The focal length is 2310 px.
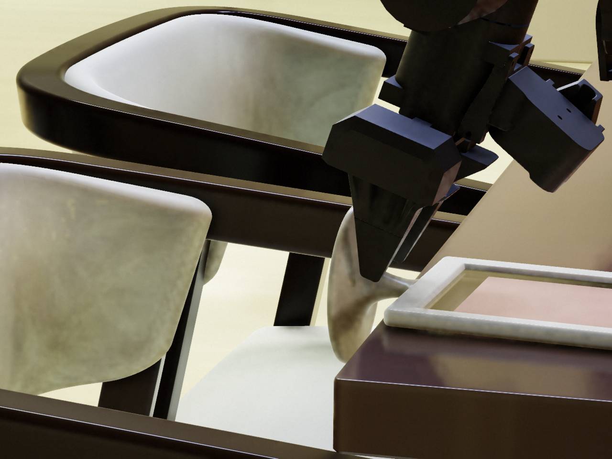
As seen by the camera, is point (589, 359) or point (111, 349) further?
point (111, 349)

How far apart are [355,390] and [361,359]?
3.5cm

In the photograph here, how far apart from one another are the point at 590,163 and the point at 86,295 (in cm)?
39.3

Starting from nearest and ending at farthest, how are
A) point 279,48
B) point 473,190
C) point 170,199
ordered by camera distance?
point 170,199 → point 473,190 → point 279,48

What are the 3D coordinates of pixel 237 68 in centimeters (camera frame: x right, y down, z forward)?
(-7.2, -16.9, 242.6)

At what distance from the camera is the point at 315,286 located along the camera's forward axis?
2.534 metres

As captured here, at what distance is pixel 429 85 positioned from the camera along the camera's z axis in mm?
1193

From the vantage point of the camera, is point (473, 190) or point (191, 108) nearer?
point (473, 190)

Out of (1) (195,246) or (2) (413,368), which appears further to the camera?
(1) (195,246)

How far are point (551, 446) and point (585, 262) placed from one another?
0.827ft

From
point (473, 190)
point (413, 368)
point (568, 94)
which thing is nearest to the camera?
point (413, 368)

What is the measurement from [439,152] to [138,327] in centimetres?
62.8

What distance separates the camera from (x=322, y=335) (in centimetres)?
247.1

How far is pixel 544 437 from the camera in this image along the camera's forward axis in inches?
43.25

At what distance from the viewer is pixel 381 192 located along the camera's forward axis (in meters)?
1.210

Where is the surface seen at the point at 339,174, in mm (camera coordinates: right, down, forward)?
(27, -45, 1892)

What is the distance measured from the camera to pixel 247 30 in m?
2.440

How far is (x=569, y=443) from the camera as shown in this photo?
1.096m

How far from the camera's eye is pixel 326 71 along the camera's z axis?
244.2cm

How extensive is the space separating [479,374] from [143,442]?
17.8 cm

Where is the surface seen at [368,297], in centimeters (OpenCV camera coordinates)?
(3.4, 3.7, 124.9)

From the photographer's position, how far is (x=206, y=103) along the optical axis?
2.351 meters

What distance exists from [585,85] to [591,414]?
217 millimetres
